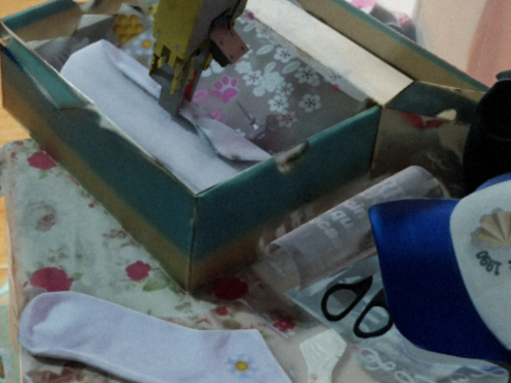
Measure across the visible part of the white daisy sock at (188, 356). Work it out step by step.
Real span ~ 25.2 cm
Endpoints: (18, 321), (289, 378)
Span in the image = sqrt((289 - 18)**2 + (378 - 321)**2) = 277 px
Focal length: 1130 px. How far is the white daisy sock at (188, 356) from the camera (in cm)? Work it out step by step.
Distance = focal length * real span / span in the image = 1130 * 25.2 / 277 = 102.8 cm
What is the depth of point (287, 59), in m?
1.19
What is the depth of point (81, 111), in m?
1.13
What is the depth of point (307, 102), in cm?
115.8
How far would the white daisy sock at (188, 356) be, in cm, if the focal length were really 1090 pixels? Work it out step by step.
Distance = focal length * real span / span in the image = 1090 * 25.2 / 277 = 99.2 cm
